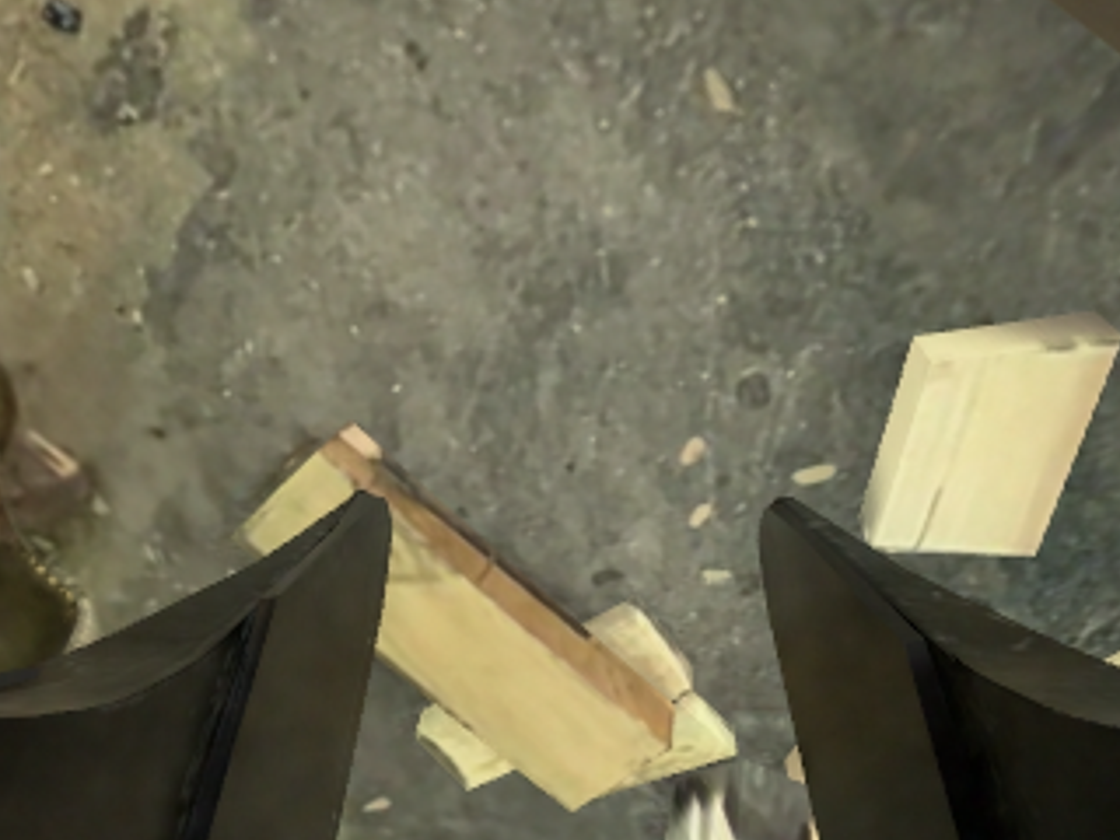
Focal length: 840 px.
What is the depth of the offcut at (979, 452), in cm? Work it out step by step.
True size ~ 5.2 cm
Opposite edges: (946, 552), (1023, 322)
Size in the image = sqrt((1023 - 946)**2 + (552 - 322)**2) = 243 px
Depth = focal length * true size / size in the image = 840 * 5.2 / 243 = 18.0 cm
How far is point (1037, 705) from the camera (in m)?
0.066
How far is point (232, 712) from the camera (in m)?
0.086
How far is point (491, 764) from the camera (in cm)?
23.2
